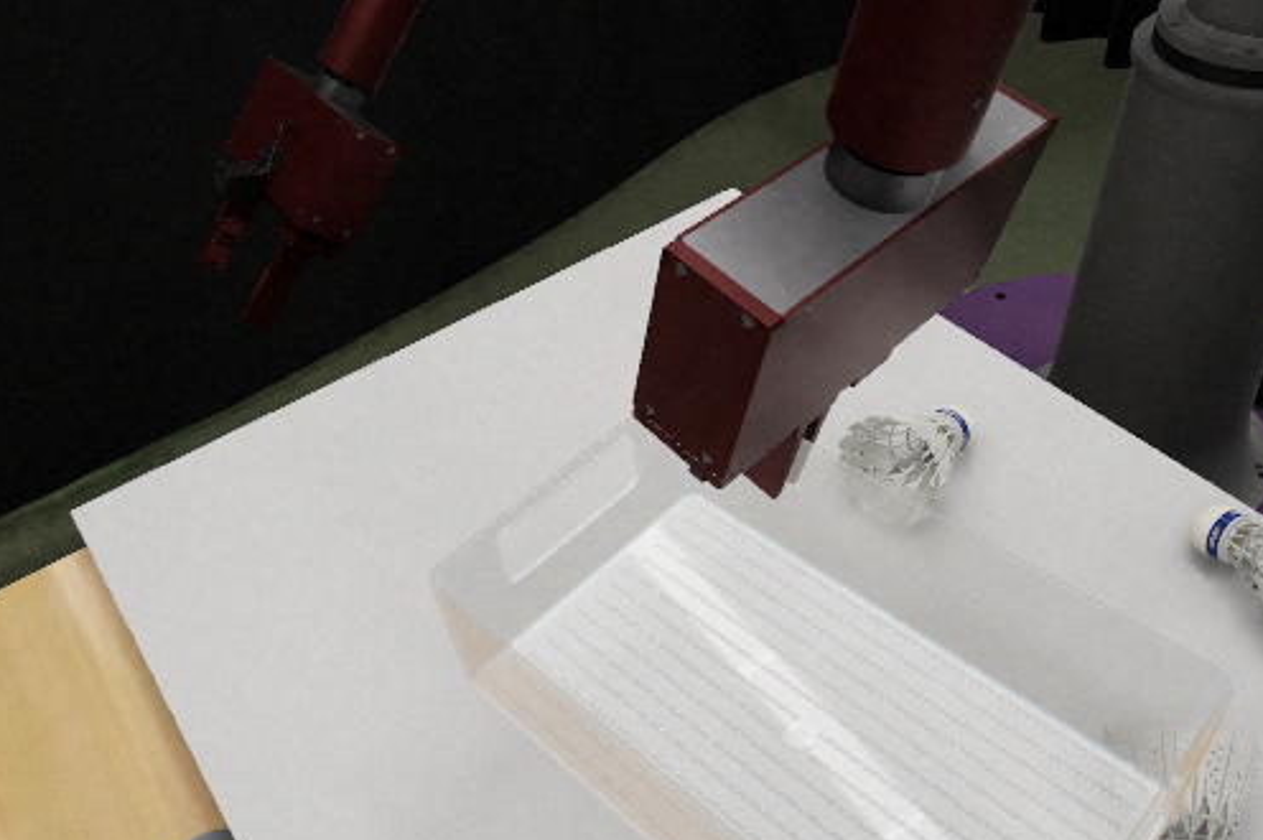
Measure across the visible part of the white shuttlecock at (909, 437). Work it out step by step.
Physical size ≈ 4.9 cm
Edges: (868, 415), (952, 461)
Apparent size = √((952 - 868)² + (461 - 415)²) = 96 px
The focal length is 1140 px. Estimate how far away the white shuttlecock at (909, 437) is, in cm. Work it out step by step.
Distance from the camera = focal length × physical size / apparent size = 1140 × 4.9 / 96 = 58.2 cm
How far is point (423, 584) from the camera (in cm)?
60.0
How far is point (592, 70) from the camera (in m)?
1.885
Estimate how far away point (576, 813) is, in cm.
49.9
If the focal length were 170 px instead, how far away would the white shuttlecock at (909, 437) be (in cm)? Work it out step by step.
Distance from the camera = focal length × physical size / apparent size = 170 × 4.9 / 96 = 8.7 cm
